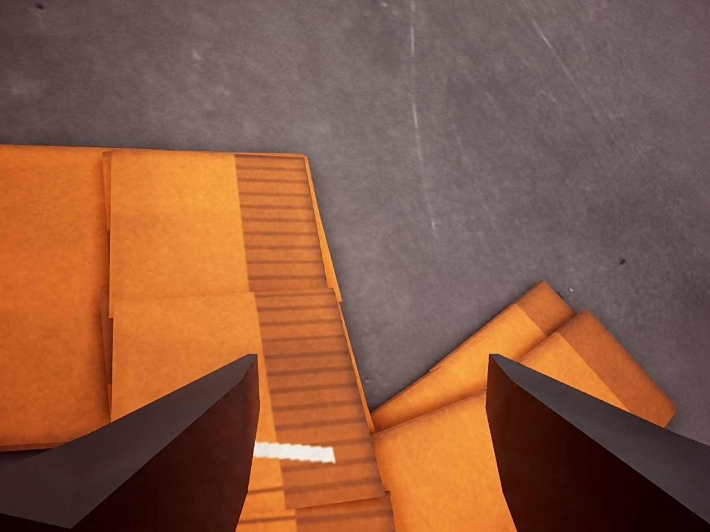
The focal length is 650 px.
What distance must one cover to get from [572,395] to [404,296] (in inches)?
8.08

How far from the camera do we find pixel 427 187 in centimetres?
32.9

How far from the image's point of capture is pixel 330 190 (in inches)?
12.21

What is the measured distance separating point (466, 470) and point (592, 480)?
17.5 cm

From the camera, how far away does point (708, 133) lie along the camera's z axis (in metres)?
0.430

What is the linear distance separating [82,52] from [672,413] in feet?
1.047

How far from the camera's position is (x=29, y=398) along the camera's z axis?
216 millimetres

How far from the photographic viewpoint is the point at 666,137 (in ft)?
1.356

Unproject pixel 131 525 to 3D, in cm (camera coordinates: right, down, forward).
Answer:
(-2.1, 2.4, 6.0)

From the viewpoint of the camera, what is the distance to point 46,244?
24.8 cm

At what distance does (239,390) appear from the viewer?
90 millimetres

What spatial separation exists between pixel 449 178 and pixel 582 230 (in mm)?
76

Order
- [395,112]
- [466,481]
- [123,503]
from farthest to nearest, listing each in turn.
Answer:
[395,112] > [466,481] > [123,503]

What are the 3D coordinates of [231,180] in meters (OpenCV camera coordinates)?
(-0.053, -0.037, 0.278)

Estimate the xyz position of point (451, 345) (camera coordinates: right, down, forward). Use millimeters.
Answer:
(42, 35, 282)

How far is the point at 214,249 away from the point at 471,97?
7.72 inches

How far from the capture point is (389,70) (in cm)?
37.1

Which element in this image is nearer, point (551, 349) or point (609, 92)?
point (551, 349)

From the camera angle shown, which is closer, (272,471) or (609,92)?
(272,471)

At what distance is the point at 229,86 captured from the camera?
0.328m

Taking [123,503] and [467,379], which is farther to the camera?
[467,379]

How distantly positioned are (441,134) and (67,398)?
22.9 centimetres

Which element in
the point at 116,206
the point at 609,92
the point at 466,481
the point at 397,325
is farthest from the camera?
the point at 609,92
